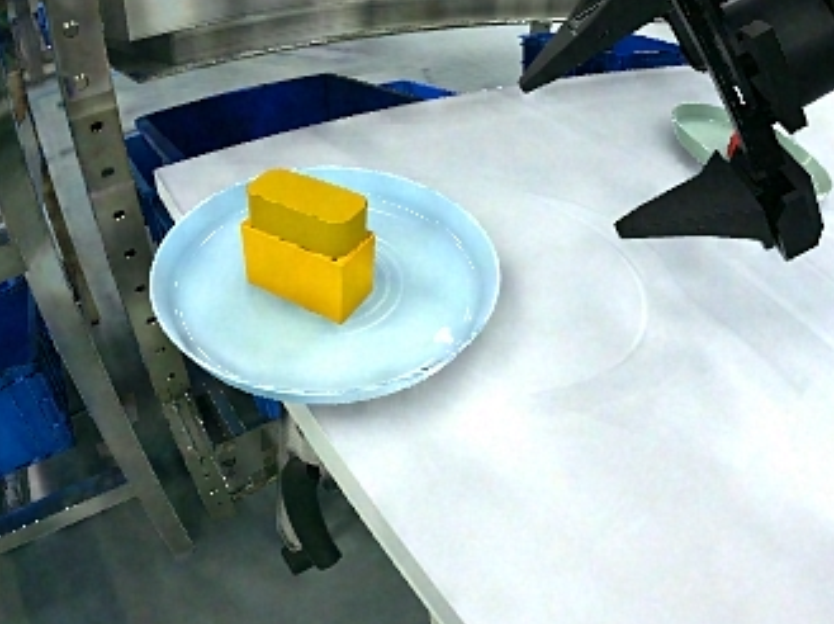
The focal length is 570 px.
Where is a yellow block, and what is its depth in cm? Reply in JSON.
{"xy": [330, 257], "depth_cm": 25.8}
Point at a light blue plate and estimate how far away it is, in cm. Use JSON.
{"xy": [457, 270], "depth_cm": 31.6}
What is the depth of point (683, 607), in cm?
18.1
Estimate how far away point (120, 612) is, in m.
0.836
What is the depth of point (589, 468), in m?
0.230
